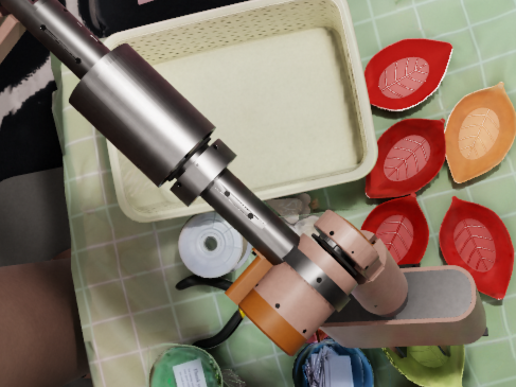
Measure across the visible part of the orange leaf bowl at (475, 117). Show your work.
Actual span ≈ 8.1 cm
Edges: (465, 96), (493, 167)
Span in the image = √((493 - 465)² + (167 - 96)²) = 76 px
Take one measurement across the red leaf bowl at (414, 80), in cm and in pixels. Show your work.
Actual span ≈ 7.6 cm
Edges: (408, 38), (408, 108)
Span in the image = 108 - 38 = 70 px
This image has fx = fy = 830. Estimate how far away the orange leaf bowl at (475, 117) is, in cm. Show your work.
Distance from the camera = focal length × actual span / span in the image = 830 × 8.1 / 76 = 88.5 cm
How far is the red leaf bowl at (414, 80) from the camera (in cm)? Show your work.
Distance from the camera = focal length × actual span / span in the image = 830 × 7.6 / 70 = 90.1 cm
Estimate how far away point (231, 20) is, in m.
0.886
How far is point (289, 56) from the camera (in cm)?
95.4
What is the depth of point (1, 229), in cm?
138.5
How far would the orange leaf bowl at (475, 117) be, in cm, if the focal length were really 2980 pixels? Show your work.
Distance from the camera = focal length × actual span / span in the image = 2980 × 8.1 / 76 = 317.6 cm
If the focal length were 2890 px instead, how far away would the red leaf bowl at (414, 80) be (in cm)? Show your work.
Distance from the camera = focal length × actual span / span in the image = 2890 × 7.6 / 70 = 313.8 cm
